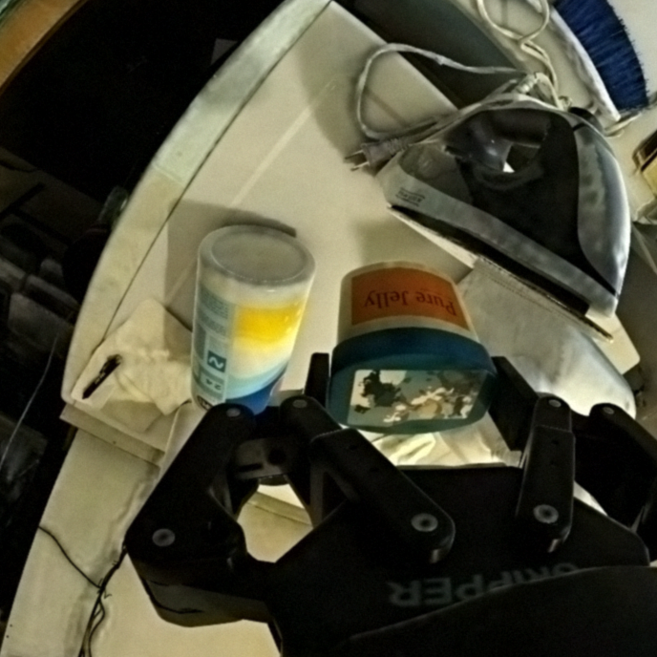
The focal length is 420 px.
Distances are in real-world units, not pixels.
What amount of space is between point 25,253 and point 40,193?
1.190 feet

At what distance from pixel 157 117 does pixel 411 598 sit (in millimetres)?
1523

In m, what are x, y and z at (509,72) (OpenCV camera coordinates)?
(0.164, -0.233, 0.304)

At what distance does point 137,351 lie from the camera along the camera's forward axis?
1.672 feet

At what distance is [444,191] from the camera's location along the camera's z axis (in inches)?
9.70

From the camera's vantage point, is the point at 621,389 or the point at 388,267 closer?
the point at 388,267

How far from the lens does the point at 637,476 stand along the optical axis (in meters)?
0.089

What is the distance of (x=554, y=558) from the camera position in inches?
2.51

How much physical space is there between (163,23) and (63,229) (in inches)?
37.16

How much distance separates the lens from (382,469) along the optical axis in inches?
3.31

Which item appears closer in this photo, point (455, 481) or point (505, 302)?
point (455, 481)

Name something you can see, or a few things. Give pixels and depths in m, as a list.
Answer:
- wipes canister (268, 266): 0.360 m
- iron power cord (389, 135): 0.339 m
- petroleum jelly jar (437, 296): 0.172 m
- crumpled beige cloth (164, 385): 0.539 m

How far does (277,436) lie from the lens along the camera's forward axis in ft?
0.369

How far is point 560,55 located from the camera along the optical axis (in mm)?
341

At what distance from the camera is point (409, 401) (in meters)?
0.152

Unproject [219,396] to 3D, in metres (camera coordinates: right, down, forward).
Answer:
(-0.113, 0.070, 0.416)

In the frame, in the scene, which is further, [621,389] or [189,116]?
[189,116]

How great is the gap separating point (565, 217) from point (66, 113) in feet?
5.363
